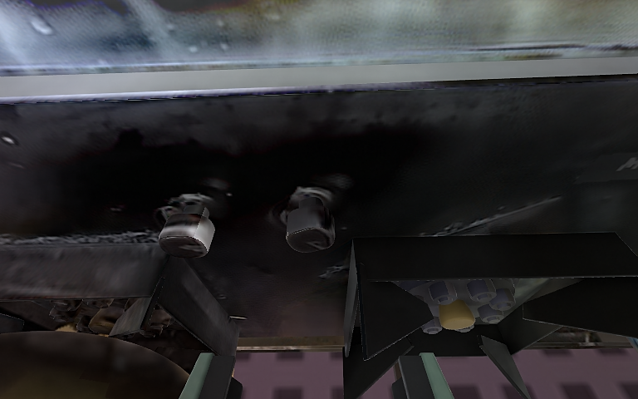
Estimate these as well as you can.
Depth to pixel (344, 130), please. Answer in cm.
16.9 cm
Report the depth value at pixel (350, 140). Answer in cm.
17.5 cm
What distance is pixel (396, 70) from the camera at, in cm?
20.3 cm
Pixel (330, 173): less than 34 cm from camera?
Yes
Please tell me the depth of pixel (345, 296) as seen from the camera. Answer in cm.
34.3 cm
